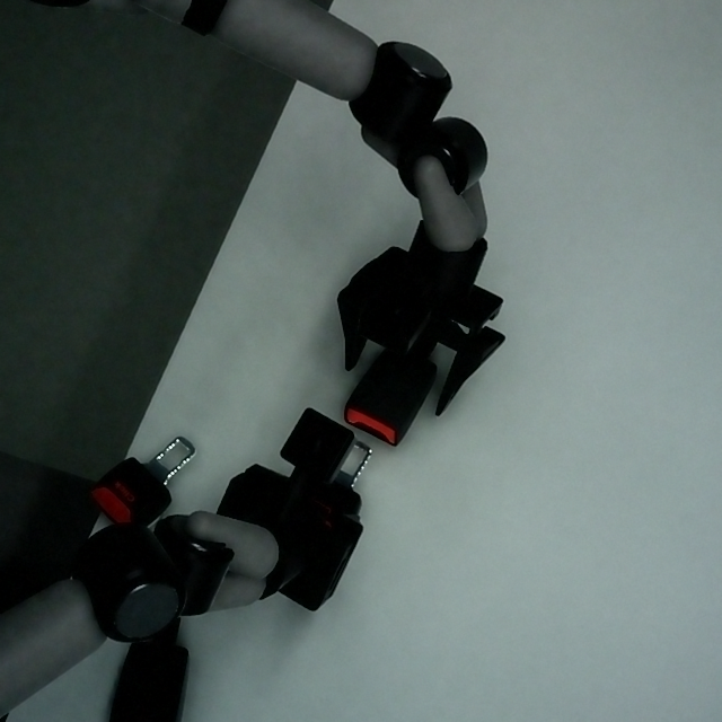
The spot at (373, 239) — depth, in m?
1.65
Which of the spot at (467, 90) or the spot at (339, 432) is the shorter distance from the camera?
spot at (339, 432)
How far from the camera would you say the black buckle extender at pixel (113, 492) is, in m?
1.53
